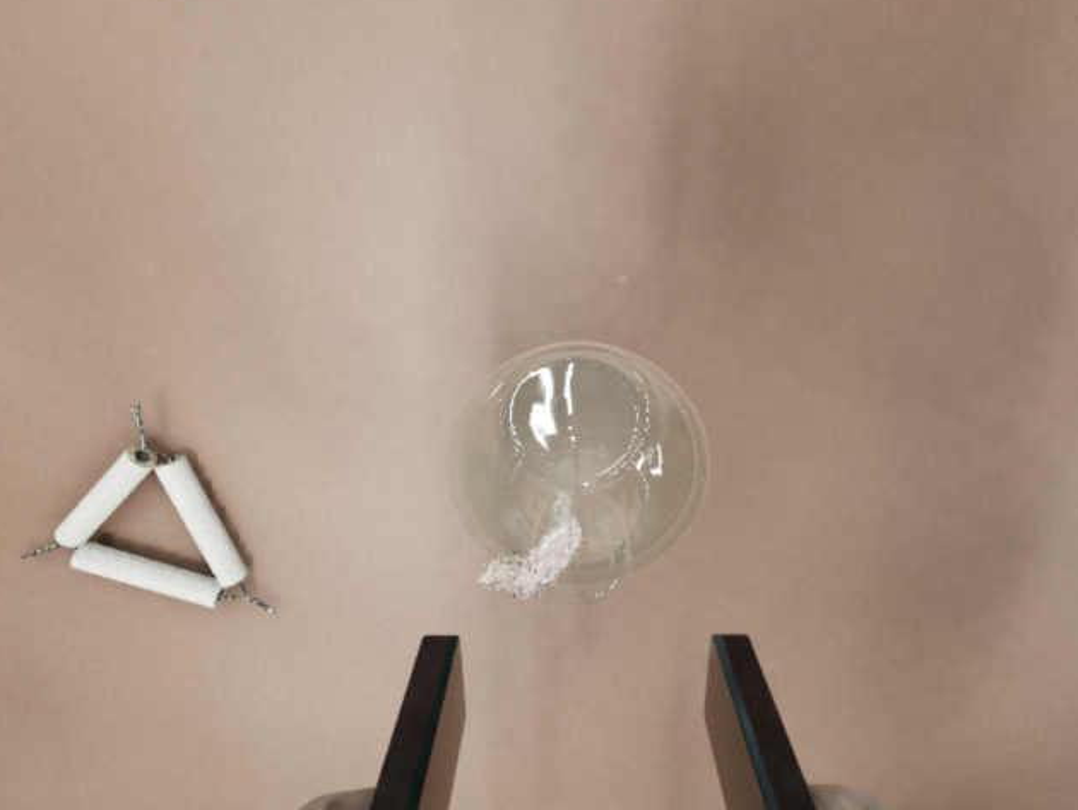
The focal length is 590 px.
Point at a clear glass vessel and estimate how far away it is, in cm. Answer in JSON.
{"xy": [604, 478], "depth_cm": 15.0}
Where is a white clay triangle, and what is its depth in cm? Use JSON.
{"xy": [221, 565], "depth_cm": 23.1}
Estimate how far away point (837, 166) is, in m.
0.191
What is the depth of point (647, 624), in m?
0.254
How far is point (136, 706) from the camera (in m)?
0.270
